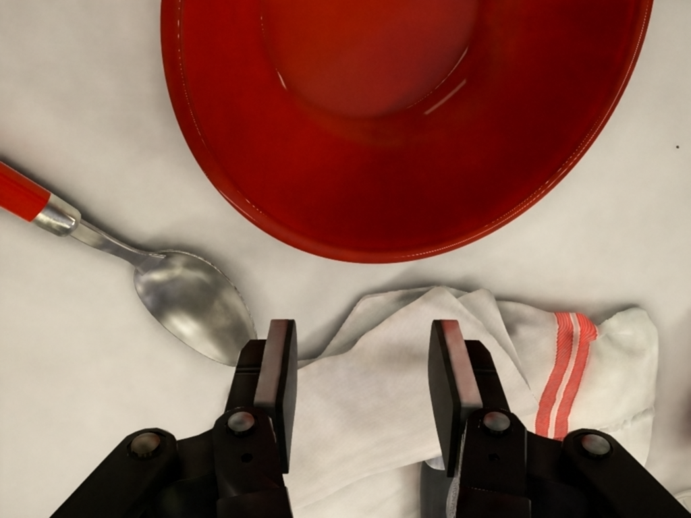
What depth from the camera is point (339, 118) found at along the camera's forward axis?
10.38 inches

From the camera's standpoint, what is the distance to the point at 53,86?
0.756 ft

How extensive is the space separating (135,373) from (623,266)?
27.1cm

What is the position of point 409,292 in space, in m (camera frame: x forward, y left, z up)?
(0.326, -0.032, -0.017)

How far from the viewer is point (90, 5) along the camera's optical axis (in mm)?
220

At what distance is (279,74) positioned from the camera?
247mm

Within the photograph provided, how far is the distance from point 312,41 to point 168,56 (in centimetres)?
7.8

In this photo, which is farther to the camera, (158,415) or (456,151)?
(158,415)

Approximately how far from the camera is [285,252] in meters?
0.297

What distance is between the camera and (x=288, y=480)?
0.355 m

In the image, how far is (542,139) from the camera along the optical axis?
25.0 cm

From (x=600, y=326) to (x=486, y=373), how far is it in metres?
0.237

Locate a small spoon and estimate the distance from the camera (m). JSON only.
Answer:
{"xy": [174, 287], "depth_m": 0.287}

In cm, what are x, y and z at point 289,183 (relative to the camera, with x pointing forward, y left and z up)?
(23.8, 2.1, 2.8)

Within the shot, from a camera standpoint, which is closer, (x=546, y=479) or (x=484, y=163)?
(x=546, y=479)

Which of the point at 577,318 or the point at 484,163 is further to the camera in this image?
the point at 577,318

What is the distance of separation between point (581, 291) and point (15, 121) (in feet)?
0.973

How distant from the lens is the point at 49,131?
238mm
